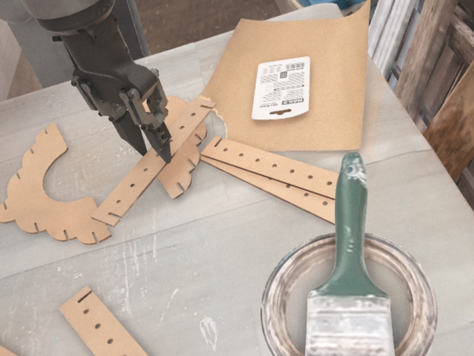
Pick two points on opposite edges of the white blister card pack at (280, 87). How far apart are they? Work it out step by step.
Physical size ~ 7.4 cm
Endpoints: (255, 87), (309, 88)
Size in the image = sqrt((309 - 255)**2 + (88 - 87)**2) = 54 px
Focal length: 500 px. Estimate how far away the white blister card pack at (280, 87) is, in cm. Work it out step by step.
Distance = focal length * physical size / size in the image = 500 * 7.4 / 54 = 68.5 cm
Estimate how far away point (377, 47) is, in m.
1.21
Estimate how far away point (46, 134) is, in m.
0.70
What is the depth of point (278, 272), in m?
0.34
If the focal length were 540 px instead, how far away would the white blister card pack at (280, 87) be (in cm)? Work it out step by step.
Distance = focal length * physical size / size in the image = 540 * 7.4 / 54 = 74.0 cm
